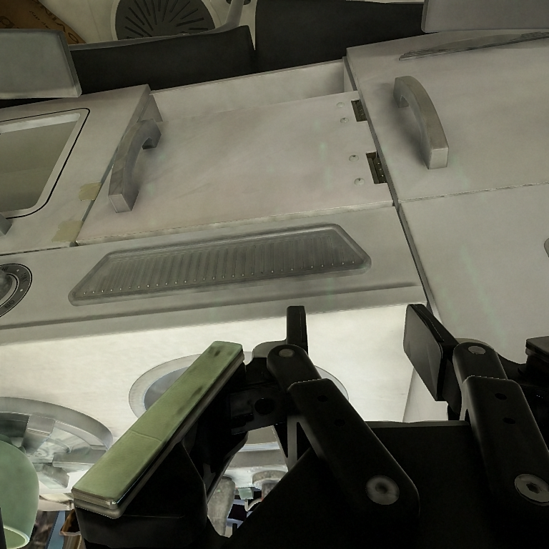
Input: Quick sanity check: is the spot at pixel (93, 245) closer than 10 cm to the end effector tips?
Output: No
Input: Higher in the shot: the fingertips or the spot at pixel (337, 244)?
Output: The spot at pixel (337, 244)
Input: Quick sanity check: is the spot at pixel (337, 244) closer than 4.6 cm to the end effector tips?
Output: No
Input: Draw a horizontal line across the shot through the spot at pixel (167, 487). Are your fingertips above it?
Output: Yes
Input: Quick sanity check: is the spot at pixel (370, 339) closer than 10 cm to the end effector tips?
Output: Yes
